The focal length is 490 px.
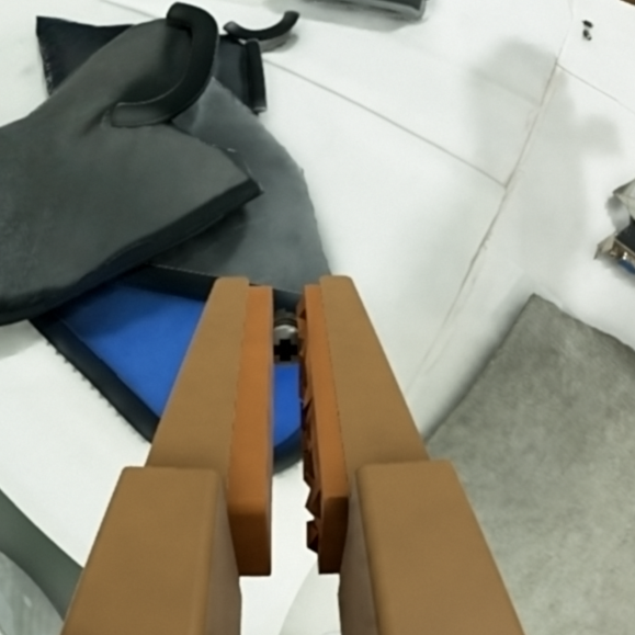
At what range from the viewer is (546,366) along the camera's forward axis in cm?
21.8

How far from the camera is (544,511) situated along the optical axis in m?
0.201

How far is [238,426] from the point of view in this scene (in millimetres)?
42

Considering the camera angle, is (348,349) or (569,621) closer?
(348,349)

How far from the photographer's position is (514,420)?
21.2 cm

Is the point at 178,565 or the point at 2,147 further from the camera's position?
the point at 2,147

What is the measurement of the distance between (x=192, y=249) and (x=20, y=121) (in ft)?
0.433

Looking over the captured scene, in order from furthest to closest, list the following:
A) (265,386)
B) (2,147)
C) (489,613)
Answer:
(2,147) → (265,386) → (489,613)

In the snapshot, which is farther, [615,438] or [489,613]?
[615,438]

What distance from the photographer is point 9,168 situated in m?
0.200

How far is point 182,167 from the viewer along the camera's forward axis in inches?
8.62

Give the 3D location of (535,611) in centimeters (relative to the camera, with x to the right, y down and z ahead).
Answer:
(10.3, 13.8, 18.8)

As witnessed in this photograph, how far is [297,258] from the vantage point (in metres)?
0.236

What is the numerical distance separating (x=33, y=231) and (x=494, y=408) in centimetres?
22.4

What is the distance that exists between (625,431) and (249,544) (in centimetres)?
24.0

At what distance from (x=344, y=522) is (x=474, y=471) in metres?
0.192

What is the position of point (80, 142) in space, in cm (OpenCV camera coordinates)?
(-12.1, -8.9, 22.1)

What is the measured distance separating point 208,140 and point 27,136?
102 millimetres

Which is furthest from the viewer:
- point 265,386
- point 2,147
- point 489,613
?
point 2,147

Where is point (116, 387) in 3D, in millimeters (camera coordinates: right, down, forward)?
(-89, 32, 206)

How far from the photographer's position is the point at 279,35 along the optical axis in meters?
0.272

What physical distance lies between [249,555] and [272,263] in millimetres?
202

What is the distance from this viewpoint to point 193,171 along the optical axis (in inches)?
8.64
